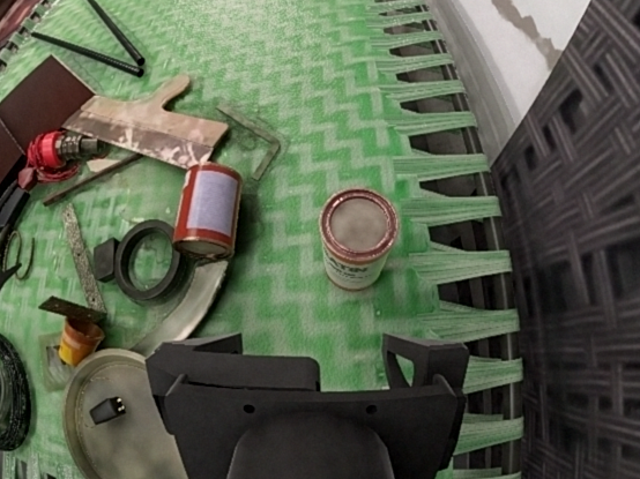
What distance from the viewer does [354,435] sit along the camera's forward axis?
0.293ft

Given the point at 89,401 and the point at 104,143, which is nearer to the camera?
the point at 89,401

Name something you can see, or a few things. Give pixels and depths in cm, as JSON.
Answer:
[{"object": "curved silvery-grey strip", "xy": [199, 296], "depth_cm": 37.5}, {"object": "dark grey ring clamp", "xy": [111, 269], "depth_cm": 38.1}, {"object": "wide scraper", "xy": [172, 147], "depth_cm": 44.6}]

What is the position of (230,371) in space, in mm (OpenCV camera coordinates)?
(-34, 50, 115)

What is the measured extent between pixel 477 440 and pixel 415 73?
1121 mm

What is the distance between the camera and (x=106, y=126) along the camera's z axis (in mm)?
461

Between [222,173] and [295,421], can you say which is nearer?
[295,421]

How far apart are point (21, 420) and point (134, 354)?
0.254 metres

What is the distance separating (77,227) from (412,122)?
1.759 ft

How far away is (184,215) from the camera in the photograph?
0.349 meters

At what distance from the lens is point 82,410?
0.318 meters

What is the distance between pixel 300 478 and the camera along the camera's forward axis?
69 mm

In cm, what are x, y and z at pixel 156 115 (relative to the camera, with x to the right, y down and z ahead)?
(-26.5, -20.2, 46.8)

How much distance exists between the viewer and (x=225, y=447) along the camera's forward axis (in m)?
0.100

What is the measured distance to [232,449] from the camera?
0.329ft

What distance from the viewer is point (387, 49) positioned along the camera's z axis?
0.512 metres

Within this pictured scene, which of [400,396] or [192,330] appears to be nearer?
[400,396]

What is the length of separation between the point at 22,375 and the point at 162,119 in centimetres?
46.3
